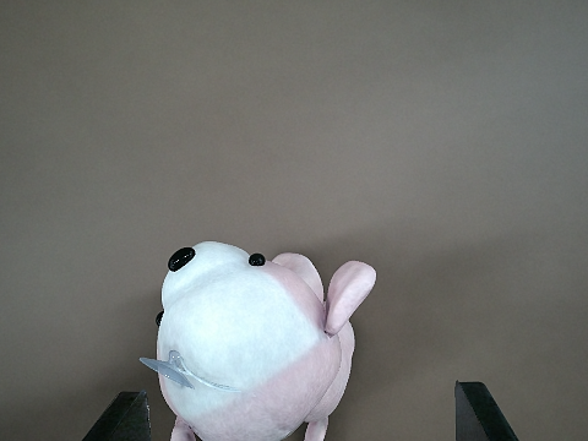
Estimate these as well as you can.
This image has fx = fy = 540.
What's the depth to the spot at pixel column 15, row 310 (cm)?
Roughly 44.8 cm
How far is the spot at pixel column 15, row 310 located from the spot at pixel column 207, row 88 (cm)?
Roughly 24.0 cm
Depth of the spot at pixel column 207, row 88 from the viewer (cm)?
Roughly 44.2 cm
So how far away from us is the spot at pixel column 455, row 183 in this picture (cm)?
Roughly 42.6 cm
